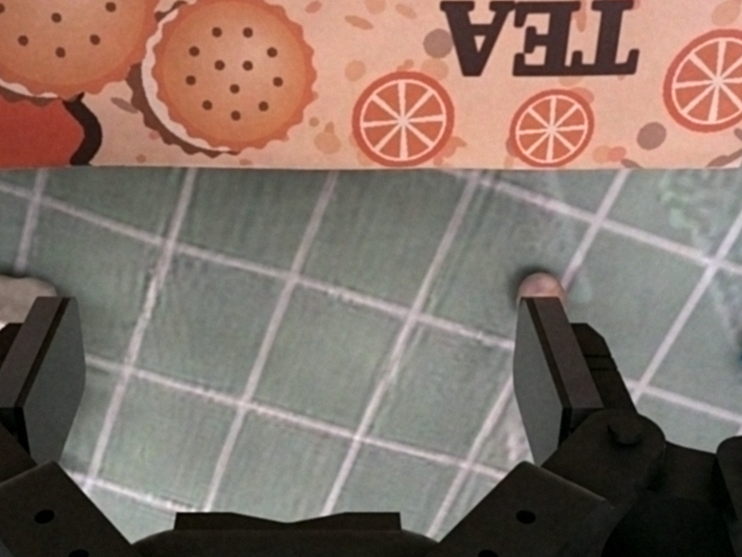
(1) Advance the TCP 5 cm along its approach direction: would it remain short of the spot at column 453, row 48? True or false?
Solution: False
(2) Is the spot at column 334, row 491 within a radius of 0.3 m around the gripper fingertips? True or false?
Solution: True
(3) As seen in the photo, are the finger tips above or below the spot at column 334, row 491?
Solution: Above
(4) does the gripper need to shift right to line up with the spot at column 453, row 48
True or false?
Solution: True
